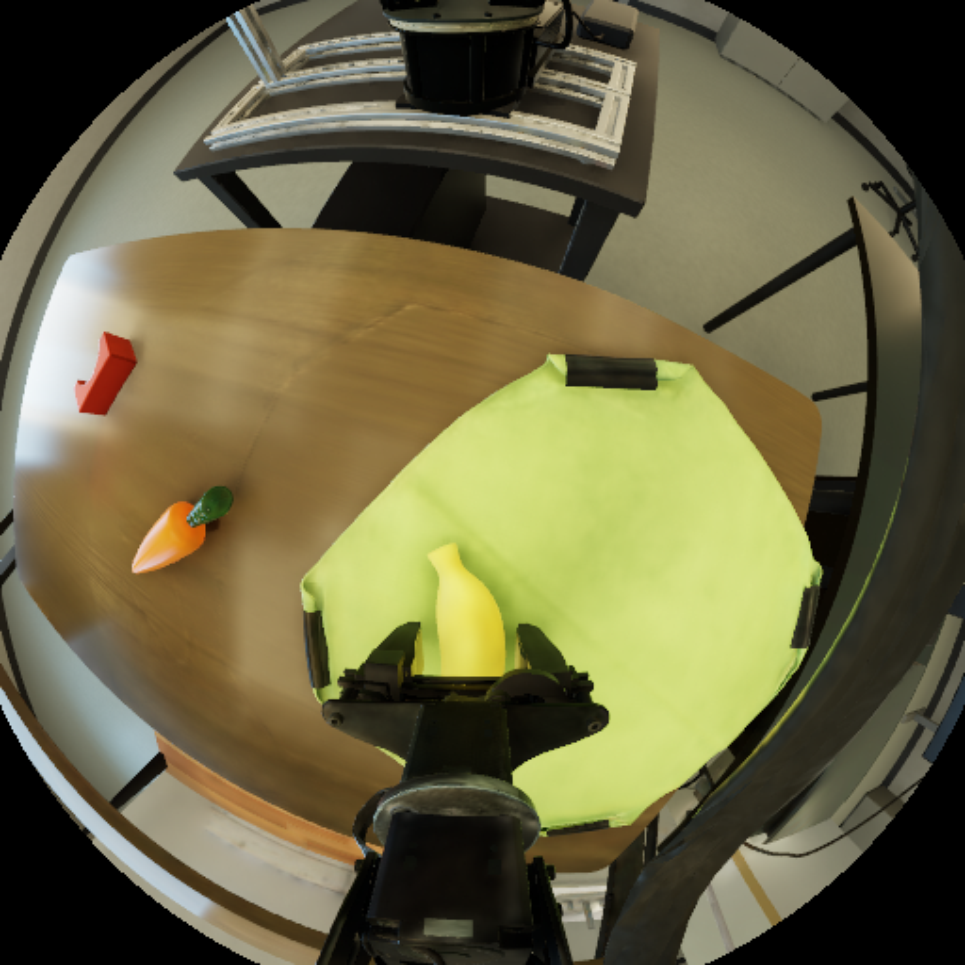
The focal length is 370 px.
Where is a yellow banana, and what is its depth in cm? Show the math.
Pixel: (458, 607)
Opposite edges: (437, 613), (497, 607)
Span in pixels = √((497 - 437)² + (613 - 607)²) = 60 px
Real span ≈ 2.7 cm
Depth = focal length × real span / span in pixels = 370 × 2.7 / 60 = 16.7 cm
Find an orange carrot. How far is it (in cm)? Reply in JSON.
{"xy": [170, 530], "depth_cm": 15.1}
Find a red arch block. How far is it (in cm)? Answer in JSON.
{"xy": [117, 355], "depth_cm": 15.6}
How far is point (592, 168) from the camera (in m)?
0.185
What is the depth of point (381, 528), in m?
0.178
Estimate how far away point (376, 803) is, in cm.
8.4
